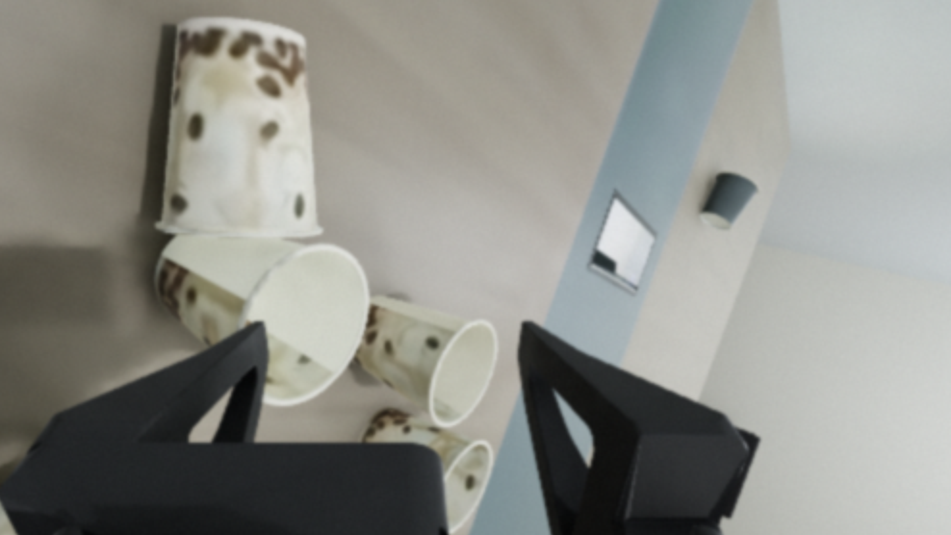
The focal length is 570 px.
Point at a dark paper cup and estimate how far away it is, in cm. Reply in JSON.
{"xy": [726, 212], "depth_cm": 109.1}
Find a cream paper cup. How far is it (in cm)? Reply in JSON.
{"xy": [243, 62], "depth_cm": 23.9}
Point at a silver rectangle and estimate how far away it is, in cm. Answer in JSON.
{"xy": [634, 239], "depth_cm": 86.9}
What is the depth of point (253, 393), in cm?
16.2
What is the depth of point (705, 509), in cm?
10.7
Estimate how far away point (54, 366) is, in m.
0.27
